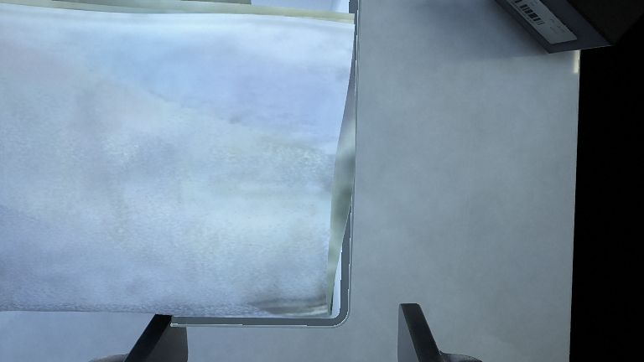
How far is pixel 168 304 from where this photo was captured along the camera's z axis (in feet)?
0.46

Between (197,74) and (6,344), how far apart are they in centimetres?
30.1

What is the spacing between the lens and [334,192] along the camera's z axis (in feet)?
0.44

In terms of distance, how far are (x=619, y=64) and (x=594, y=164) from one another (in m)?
0.23

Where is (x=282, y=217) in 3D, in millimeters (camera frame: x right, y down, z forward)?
(-10, 10, 136)

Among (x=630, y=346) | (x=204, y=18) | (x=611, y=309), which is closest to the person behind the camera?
(x=204, y=18)

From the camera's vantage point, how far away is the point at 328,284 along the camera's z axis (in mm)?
143

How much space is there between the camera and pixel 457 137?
310mm

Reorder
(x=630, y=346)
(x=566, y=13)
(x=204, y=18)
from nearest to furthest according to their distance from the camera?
(x=204, y=18)
(x=566, y=13)
(x=630, y=346)

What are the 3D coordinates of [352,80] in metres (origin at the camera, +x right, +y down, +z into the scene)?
(0.007, -0.024, 0.123)

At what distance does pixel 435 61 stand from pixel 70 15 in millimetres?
223

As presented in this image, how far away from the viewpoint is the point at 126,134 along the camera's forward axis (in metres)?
0.13

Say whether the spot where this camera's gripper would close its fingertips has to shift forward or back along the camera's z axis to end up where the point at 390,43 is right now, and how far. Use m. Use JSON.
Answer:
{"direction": "forward", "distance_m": 0.125}

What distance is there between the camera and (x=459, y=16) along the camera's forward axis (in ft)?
0.97

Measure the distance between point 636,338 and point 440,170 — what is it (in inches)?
49.47

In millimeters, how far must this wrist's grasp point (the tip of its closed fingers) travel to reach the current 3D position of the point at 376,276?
158

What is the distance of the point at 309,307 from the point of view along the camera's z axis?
145mm

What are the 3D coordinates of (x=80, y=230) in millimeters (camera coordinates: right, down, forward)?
(-63, 13, 133)

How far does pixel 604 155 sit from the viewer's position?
3.895 feet

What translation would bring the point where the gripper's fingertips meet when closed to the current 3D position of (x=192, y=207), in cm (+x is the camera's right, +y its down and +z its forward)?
(-2.4, -4.0, -4.0)

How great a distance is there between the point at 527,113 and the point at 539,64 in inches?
1.16

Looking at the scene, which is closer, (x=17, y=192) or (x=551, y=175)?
(x=17, y=192)

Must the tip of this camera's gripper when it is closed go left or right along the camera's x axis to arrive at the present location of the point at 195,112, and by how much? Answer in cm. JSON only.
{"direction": "left", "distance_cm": 2.1}

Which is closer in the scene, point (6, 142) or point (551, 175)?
point (6, 142)

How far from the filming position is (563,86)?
30.6 centimetres

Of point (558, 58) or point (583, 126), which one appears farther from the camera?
point (583, 126)

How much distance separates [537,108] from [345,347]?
0.627ft
